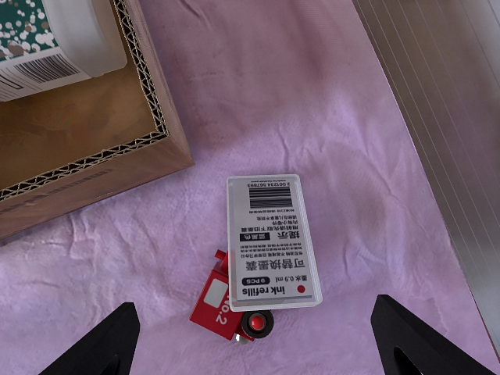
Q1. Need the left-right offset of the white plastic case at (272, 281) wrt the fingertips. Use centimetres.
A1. Right by 1.1 centimetres.

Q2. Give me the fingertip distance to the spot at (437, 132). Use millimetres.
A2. 443 millimetres.

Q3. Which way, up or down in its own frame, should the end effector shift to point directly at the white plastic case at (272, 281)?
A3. Down.

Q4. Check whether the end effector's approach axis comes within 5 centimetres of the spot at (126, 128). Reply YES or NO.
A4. NO.

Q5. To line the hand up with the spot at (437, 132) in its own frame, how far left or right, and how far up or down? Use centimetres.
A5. Right by 28.5 centimetres, down by 3.2 centimetres.

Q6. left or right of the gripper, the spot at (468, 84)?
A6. Right.

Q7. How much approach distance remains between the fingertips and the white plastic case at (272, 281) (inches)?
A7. 1.8 inches.

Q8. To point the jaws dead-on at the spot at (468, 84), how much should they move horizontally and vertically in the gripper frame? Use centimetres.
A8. Right by 27.1 centimetres, up by 4.1 centimetres.

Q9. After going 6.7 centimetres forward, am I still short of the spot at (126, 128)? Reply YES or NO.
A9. YES.

